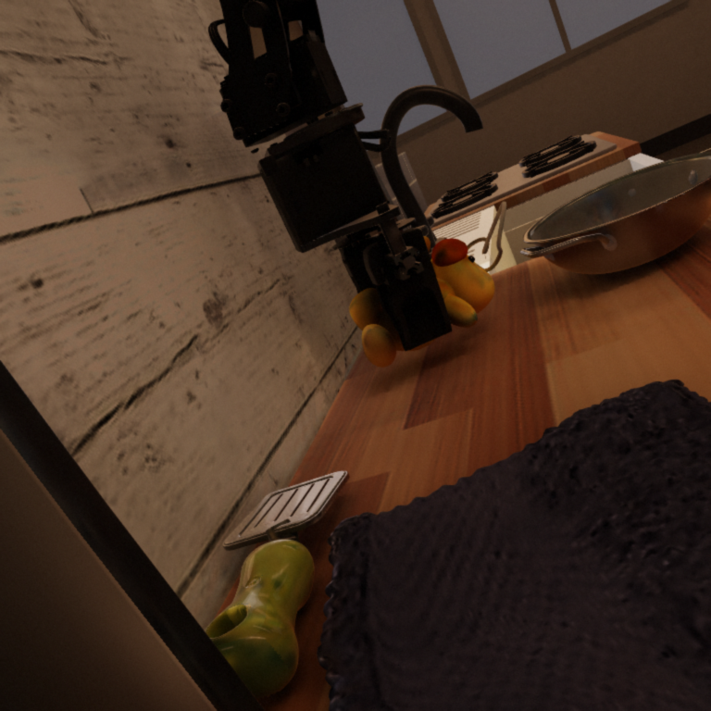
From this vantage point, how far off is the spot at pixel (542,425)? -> 201 mm from the camera.
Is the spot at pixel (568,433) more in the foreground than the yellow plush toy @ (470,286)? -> yes
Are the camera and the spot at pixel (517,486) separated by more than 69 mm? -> yes
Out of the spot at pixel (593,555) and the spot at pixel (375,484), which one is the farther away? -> The more distant is the spot at pixel (375,484).
